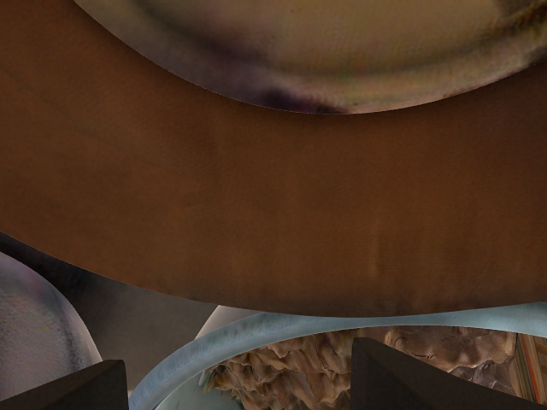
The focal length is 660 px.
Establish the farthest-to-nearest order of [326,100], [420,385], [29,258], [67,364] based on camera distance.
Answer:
[29,258], [67,364], [326,100], [420,385]

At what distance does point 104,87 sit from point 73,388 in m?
0.14

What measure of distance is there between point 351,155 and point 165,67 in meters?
0.07

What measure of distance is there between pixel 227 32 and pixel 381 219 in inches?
3.31

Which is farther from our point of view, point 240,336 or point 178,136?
point 240,336

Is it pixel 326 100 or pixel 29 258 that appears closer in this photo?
pixel 326 100

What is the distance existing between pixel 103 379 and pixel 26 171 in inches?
6.30

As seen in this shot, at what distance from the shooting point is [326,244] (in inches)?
9.29

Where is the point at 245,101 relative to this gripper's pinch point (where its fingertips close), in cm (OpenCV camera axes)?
(-0.3, -5.8, 8.9)

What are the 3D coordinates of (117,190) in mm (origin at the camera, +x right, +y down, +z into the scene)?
(-55, -5, 230)

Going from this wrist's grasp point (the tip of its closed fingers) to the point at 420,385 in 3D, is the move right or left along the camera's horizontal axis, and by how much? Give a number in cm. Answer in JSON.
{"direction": "right", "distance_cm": 1.9}

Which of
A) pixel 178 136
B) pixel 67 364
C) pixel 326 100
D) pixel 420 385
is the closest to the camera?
pixel 420 385

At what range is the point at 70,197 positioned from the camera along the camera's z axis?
0.23 m

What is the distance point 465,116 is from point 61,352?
28.1 cm

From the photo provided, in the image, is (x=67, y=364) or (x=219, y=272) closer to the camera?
(x=219, y=272)

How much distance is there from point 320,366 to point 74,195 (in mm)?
205

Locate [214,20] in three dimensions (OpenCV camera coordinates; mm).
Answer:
(-16, -51, 182)

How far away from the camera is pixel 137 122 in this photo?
0.21 metres

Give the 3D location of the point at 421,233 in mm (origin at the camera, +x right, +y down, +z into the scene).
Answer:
(52, 10, 228)

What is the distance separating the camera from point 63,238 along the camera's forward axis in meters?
0.25

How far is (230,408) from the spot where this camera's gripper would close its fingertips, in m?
0.41

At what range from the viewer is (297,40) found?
0.599 feet

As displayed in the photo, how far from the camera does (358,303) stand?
25.4cm

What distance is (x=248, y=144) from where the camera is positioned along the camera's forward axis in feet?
0.69

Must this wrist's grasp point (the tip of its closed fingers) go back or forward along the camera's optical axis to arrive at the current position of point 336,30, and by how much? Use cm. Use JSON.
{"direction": "forward", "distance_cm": 7.9}

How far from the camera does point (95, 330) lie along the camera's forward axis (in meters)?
0.50

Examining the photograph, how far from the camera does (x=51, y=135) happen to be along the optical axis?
0.22 m
